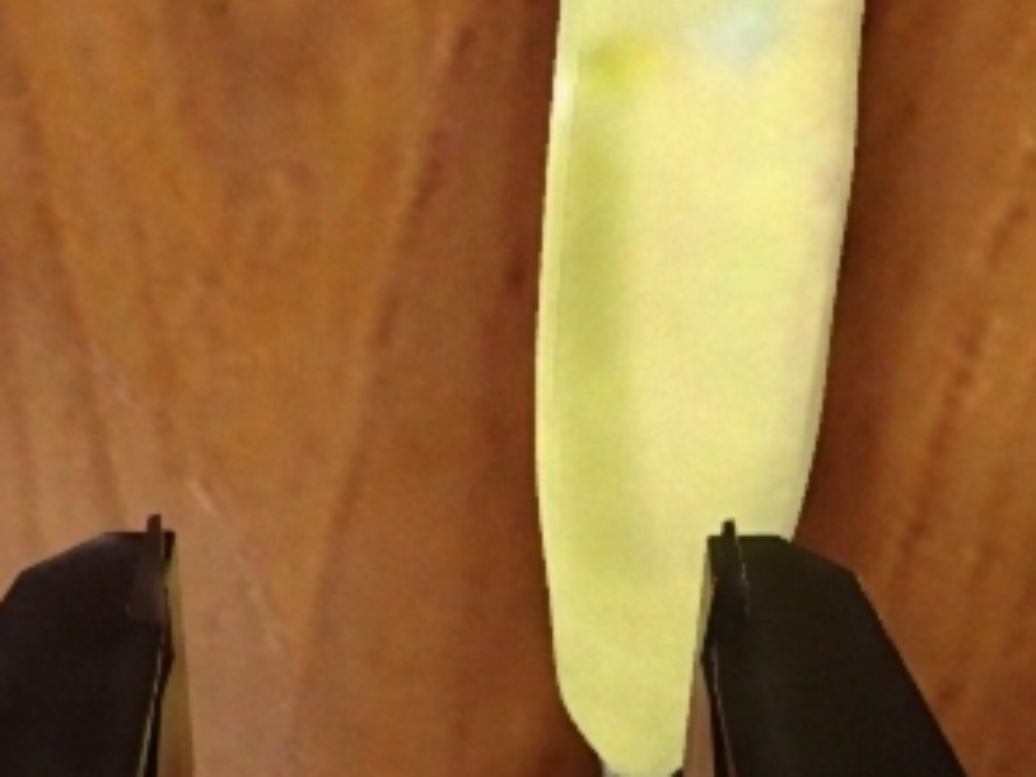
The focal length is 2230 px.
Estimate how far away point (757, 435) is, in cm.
16.3
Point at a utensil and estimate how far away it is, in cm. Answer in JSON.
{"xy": [743, 124], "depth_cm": 14.9}
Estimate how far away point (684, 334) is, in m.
0.159
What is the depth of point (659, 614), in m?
0.174
